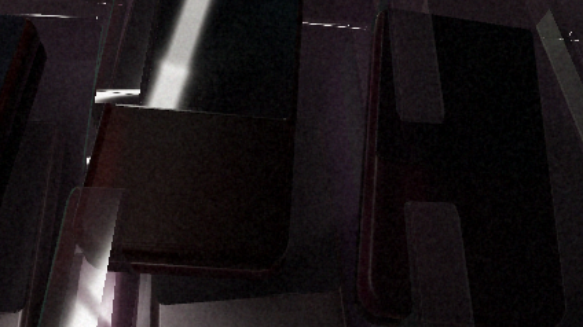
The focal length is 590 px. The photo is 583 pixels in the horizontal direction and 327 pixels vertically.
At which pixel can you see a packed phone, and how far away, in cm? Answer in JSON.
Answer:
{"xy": [498, 184], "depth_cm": 16.0}

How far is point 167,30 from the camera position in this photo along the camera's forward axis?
17.9cm

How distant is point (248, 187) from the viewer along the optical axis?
6.07 inches

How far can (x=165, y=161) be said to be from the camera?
0.515 ft

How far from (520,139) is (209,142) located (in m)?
0.088

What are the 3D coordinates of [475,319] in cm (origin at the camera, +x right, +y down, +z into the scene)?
(4.5, 3.8, 14.0)

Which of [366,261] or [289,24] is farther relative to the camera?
[289,24]

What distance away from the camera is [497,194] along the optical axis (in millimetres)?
158

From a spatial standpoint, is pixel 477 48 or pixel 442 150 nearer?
pixel 442 150

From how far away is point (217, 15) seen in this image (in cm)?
18.4

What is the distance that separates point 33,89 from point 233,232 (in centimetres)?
8.0

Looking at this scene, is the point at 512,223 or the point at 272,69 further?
the point at 272,69

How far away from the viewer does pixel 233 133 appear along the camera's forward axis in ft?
0.534

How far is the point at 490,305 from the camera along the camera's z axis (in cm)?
14.1

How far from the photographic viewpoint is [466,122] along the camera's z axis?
0.554 ft

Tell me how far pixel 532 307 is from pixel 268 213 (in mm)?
70

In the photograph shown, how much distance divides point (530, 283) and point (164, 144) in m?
0.101

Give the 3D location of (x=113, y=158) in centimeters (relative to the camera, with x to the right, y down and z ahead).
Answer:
(-4.6, -0.1, 15.6)
